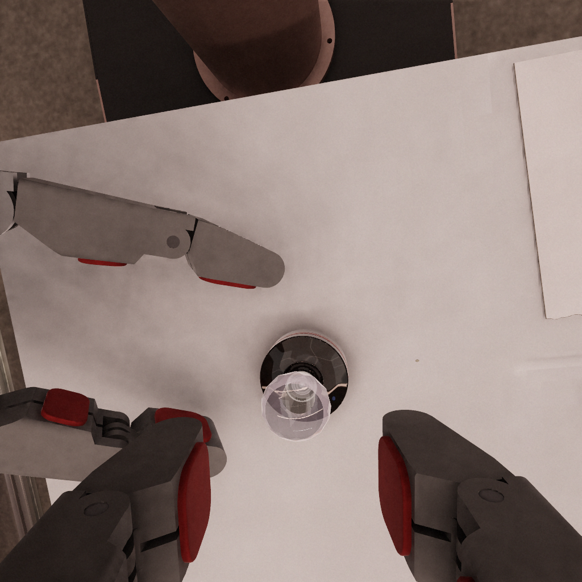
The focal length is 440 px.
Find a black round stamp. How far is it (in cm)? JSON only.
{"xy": [307, 390], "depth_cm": 21.0}
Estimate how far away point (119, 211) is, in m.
0.193
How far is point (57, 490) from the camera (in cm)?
31.7
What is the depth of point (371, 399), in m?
0.280
